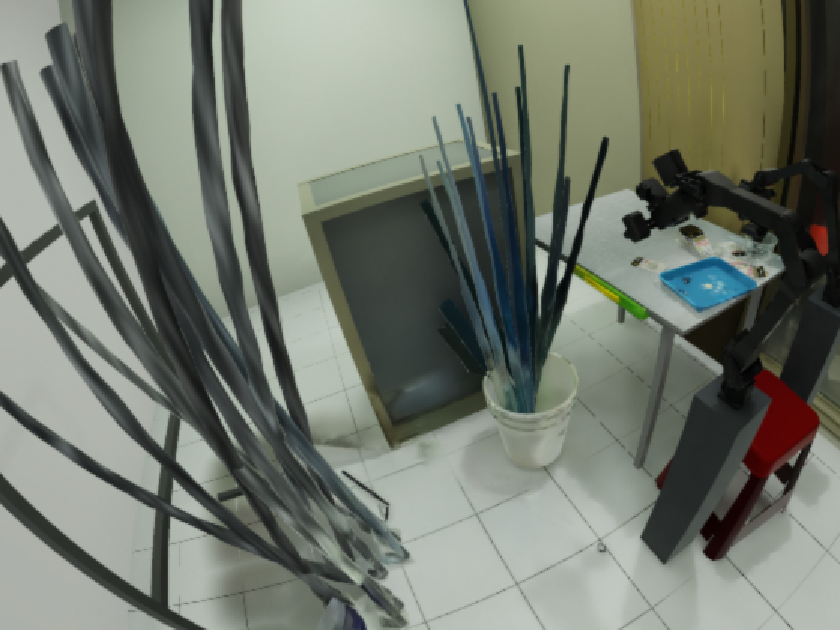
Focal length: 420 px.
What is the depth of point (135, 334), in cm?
54.4
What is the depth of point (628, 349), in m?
2.01
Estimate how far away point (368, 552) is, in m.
1.09
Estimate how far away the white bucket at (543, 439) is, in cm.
145.2
